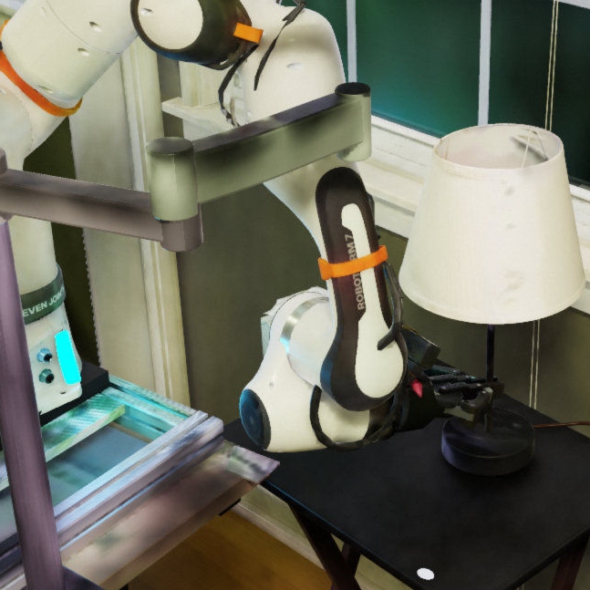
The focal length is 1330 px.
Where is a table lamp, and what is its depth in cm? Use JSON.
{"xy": [521, 229], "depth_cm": 150.4}
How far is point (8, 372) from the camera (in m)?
1.228
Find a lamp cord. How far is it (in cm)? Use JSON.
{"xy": [576, 423], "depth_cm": 174.5}
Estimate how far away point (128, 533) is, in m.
1.490
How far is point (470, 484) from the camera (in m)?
1.654
